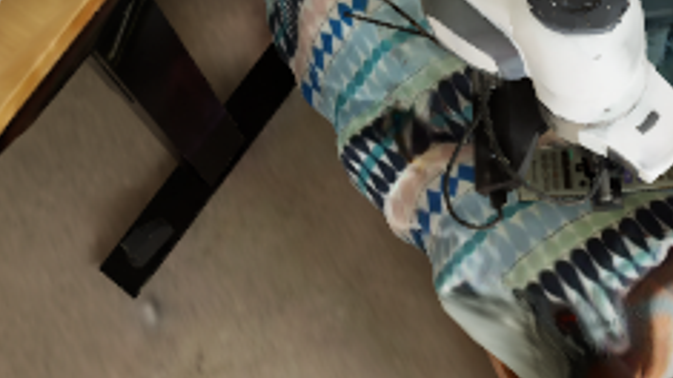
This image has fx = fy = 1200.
the spot at pixel (75, 327) distance from viewpoint - 2.0 m
extra camera distance the spot at pixel (259, 41) compared to the spot at pixel (602, 1) - 1.3 m
closer to camera (the spot at pixel (121, 150) vs the spot at pixel (545, 35)) - the spot at pixel (545, 35)
viewer distance to the spot at pixel (359, 365) - 1.9 m
the spot at pixel (327, 319) camera range - 2.0 m
